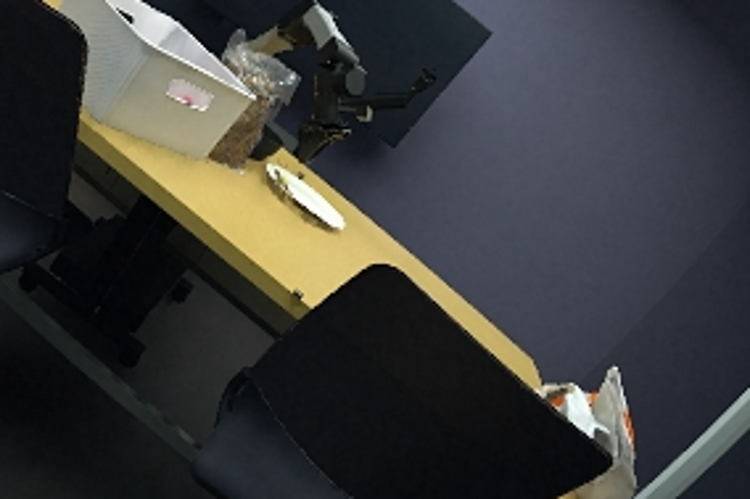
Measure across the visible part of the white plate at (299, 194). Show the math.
Real size ≈ 21.6 cm
Opposite edges: (267, 168), (340, 226)
Size in pixels = sqrt((340 - 267)^2 + (226 - 168)^2) = 93 px
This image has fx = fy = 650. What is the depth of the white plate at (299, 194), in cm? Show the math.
Distance = focal length * real size / size in pixels = 650 * 21.6 / 93 = 151.0 cm
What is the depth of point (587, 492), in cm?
112.7
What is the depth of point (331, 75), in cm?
135.1
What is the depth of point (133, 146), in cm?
101.5
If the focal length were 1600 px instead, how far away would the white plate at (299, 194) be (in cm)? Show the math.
Distance = focal length * real size / size in pixels = 1600 * 21.6 / 93 = 371.6 cm
